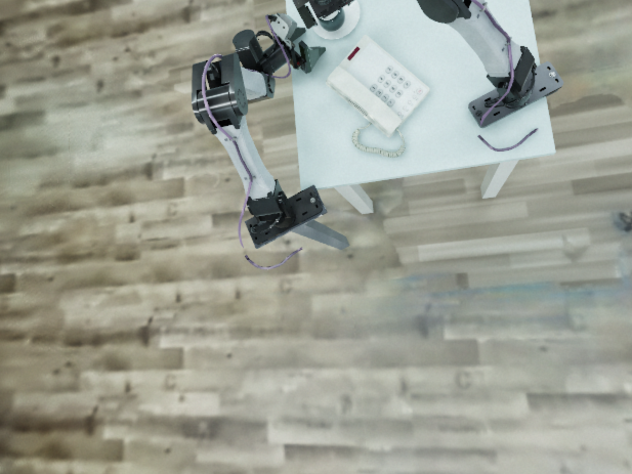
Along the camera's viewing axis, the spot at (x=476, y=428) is 6 feet out.
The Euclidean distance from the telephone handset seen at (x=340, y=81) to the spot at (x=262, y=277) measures 4 feet.
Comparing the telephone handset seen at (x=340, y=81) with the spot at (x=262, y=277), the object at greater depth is the spot at (x=262, y=277).
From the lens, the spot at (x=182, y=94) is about 7 feet away.
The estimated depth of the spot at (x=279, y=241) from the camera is 6 feet.
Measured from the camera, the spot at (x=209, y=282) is 7 feet away.
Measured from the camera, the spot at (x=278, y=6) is 7 feet away.
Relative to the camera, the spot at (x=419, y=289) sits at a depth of 6 feet.
